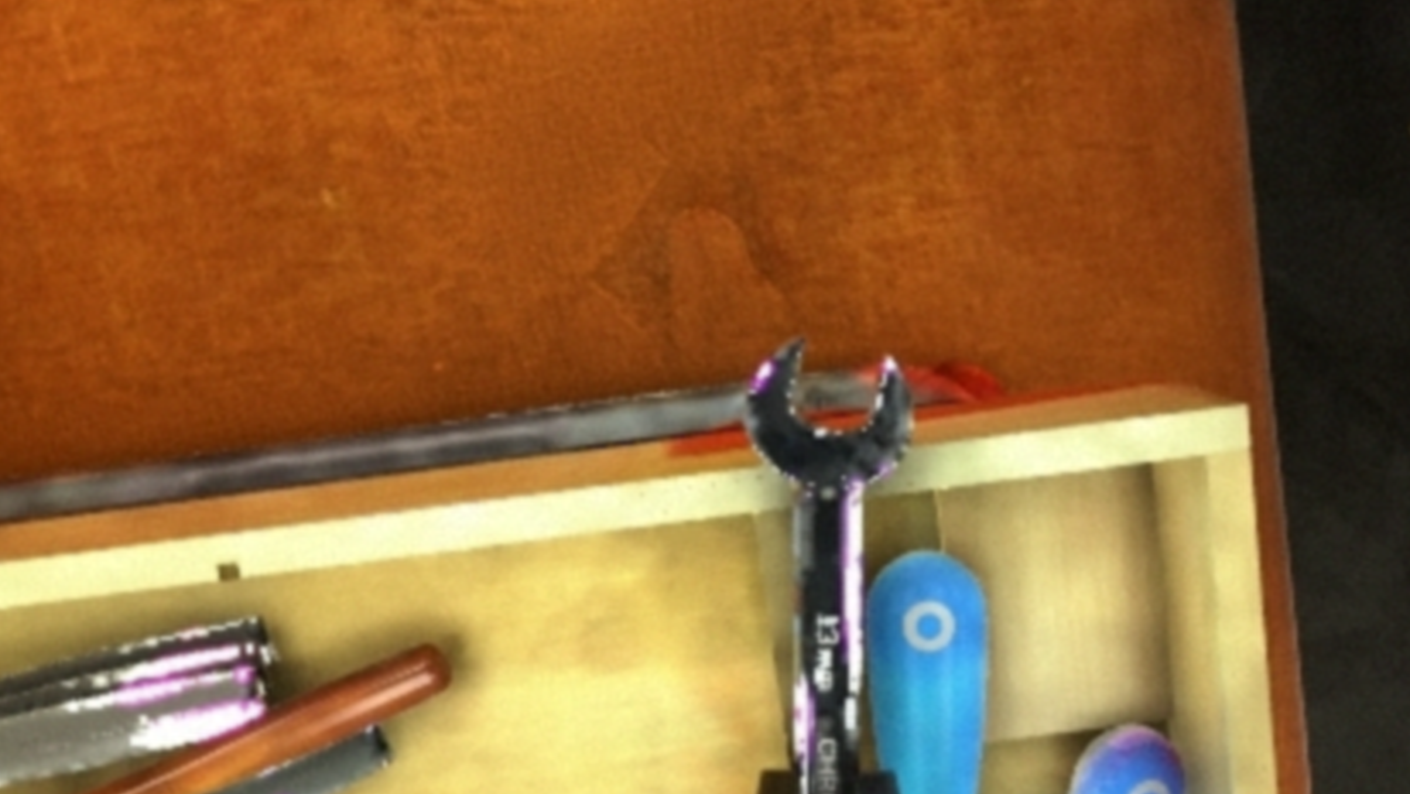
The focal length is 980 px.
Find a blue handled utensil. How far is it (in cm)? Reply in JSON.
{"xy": [942, 610], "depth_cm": 19.5}
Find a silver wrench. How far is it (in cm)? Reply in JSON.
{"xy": [836, 604], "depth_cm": 16.4}
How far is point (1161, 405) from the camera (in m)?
0.183
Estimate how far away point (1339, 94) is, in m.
0.770
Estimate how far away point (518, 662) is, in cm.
21.5
